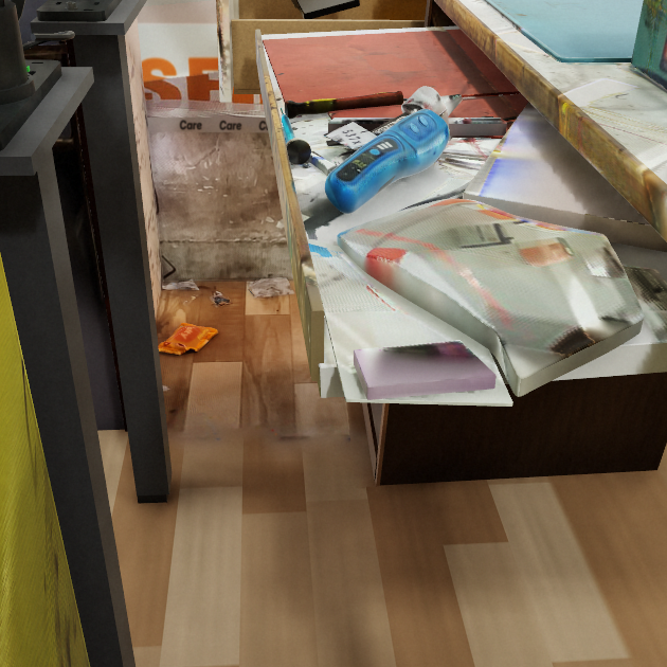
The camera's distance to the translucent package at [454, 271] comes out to 37.8 cm.
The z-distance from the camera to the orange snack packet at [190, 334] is 169.2 cm.
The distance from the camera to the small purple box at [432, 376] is 32.3 cm.
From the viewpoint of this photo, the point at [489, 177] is 49.0 cm away.
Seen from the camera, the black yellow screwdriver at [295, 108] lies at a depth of 63.8 cm.
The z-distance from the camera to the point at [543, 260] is 39.7 cm.
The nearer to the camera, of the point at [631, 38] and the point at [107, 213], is the point at [631, 38].
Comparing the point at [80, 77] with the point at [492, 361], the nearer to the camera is the point at [492, 361].
